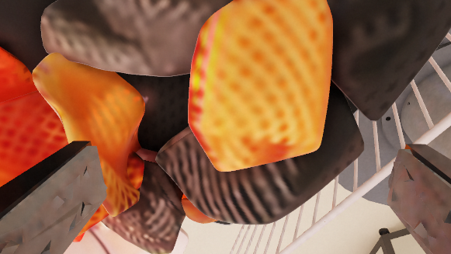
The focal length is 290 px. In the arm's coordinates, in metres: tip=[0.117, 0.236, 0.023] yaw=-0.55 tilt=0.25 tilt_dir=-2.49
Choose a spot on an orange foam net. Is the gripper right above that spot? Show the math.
Orange foam net: at (267, 36)
Going straight down, the gripper lands at: (257, 76)
Gap right in the picture ≈ 0.002 m
Gap up in the picture ≈ 0.013 m
Picture right, in the arm's axes = (cos(yaw), sin(yaw)) = (cos(-0.55), sin(-0.55)) = (0.853, -0.523)
Picture up, in the arm's axes = (-sin(yaw), cos(yaw)) = (0.523, 0.853)
Move = gap right * picture right + gap up * picture up = 0.002 * (0.853, -0.523) + 0.013 * (0.523, 0.853) = (0.009, 0.010) m
Target = tip + move = (0.117, 0.236) + (0.009, 0.010) = (0.126, 0.246) m
Distance to move = sqrt(0.009^2 + 0.010^2) = 0.013 m
Lined up (within 0.02 m)? 0.013 < 0.02, so yes
